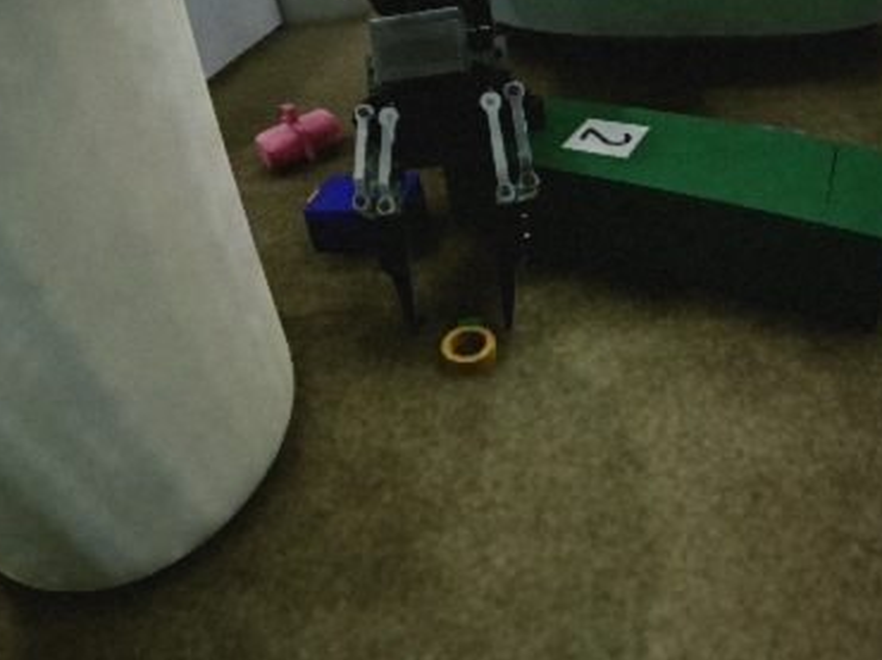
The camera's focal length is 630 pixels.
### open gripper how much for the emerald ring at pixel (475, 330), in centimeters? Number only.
2.7

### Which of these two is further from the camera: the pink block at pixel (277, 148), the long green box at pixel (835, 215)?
pink block

